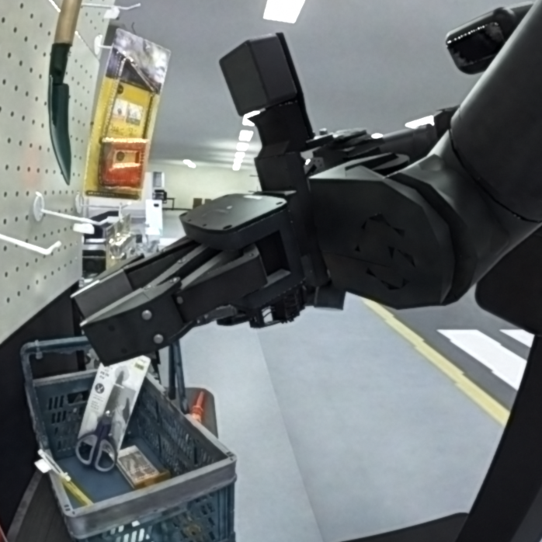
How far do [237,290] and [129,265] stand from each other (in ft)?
0.275

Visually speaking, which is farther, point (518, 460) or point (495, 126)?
point (518, 460)

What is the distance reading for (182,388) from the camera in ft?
1.560

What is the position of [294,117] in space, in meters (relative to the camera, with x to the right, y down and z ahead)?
(0.013, -0.097, 0.227)

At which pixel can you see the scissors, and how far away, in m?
(112, 387), 0.543 m

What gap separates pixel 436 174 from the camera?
17.4 cm

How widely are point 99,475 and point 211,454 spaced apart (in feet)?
0.785

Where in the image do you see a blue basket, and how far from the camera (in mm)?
(187,487), 340 mm

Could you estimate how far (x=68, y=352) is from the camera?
38.0 centimetres

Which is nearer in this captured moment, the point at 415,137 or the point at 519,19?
the point at 519,19

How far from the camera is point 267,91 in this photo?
0.686ft

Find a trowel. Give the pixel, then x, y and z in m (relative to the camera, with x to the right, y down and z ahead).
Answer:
(60,64), at (-0.179, -0.175, 0.256)

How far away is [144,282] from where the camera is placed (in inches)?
9.31

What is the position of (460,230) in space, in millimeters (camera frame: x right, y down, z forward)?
(88, -20, 163)

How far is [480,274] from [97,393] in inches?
21.98

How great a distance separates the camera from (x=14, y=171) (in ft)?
1.161

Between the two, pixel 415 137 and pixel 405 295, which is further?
pixel 415 137

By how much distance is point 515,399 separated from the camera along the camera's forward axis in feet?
2.058

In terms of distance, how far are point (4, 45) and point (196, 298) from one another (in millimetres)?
341

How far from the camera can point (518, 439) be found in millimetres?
599
